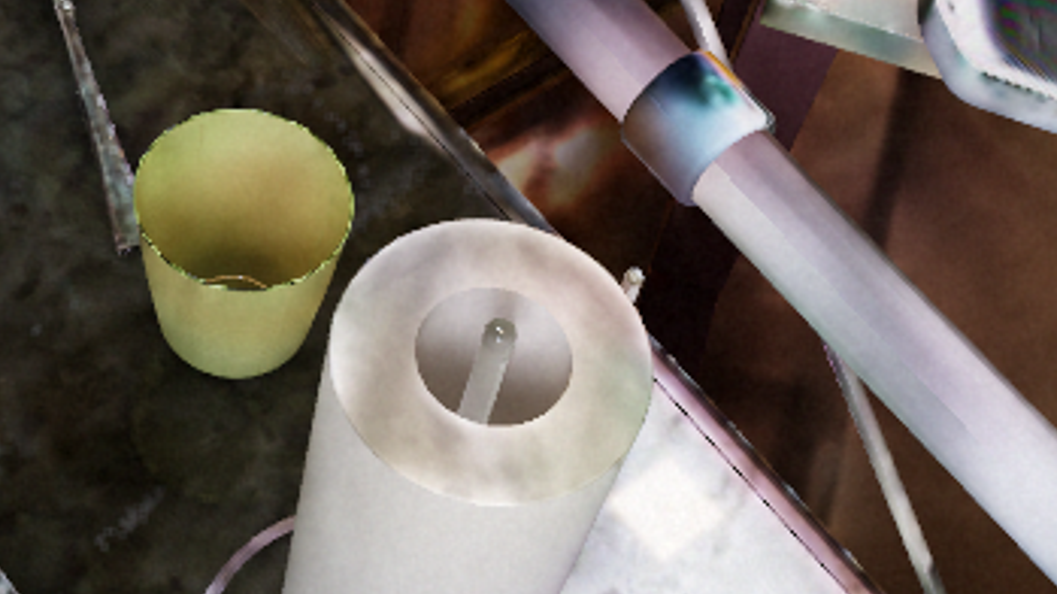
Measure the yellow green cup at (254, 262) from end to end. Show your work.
Actual size ≈ 9.7 cm
Endpoints: (224, 109), (275, 366)
Size in pixels = √((275 - 224)² + (366 - 109)²) = 262 px
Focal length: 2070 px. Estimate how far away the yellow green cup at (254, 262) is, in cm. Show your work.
Depth = focal length × actual size / size in pixels = 2070 × 9.7 / 262 = 76.6 cm
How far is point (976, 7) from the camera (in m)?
1.073
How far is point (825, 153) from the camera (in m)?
2.071
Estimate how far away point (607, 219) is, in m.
1.978
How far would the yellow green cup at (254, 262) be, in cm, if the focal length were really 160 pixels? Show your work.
Depth = focal length × actual size / size in pixels = 160 × 9.7 / 262 = 5.9 cm
